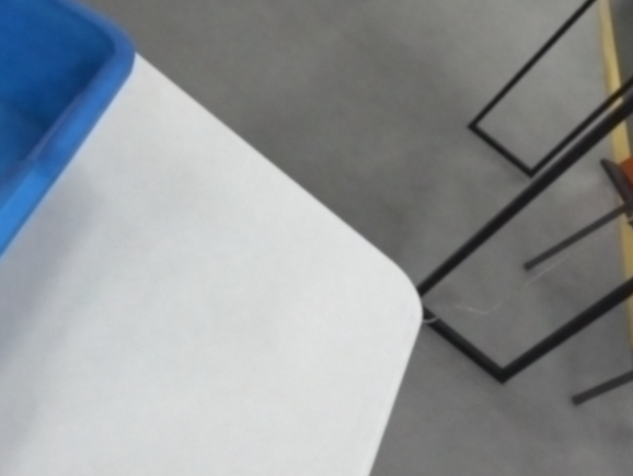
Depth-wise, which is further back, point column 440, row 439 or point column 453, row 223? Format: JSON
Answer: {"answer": "point column 453, row 223"}
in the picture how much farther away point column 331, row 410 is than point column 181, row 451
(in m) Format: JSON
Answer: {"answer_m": 0.07}
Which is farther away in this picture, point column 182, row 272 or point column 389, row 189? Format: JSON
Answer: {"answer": "point column 389, row 189"}
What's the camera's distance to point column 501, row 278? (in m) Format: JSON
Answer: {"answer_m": 2.07}
